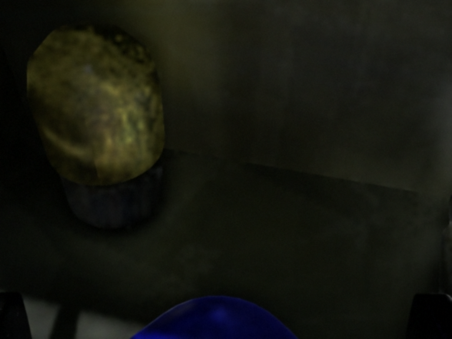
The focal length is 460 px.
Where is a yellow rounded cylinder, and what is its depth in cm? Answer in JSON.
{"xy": [75, 113], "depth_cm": 13.1}
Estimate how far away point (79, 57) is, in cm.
12.8
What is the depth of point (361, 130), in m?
0.176
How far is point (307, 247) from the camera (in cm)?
16.8
